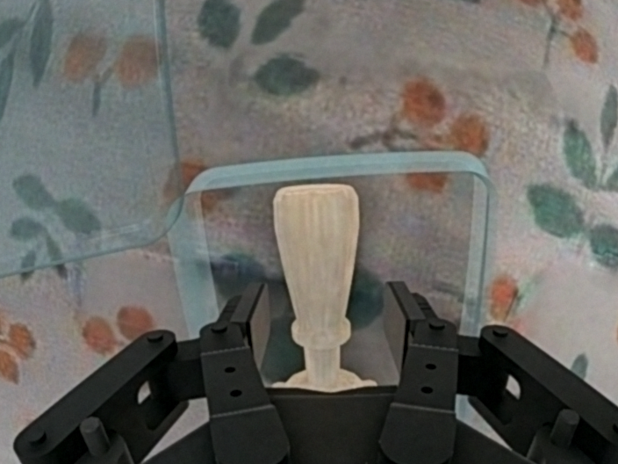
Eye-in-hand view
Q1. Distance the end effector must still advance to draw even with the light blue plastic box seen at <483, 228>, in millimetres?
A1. 18

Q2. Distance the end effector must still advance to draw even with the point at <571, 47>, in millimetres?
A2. 24

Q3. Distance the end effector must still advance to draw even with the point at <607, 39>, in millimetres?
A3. 25

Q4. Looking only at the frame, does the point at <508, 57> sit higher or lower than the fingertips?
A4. higher

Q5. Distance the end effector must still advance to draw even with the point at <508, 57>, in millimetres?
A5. 23

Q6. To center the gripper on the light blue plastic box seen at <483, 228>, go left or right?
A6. right

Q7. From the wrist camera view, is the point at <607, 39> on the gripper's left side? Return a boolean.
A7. false

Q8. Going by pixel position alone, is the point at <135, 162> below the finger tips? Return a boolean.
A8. false

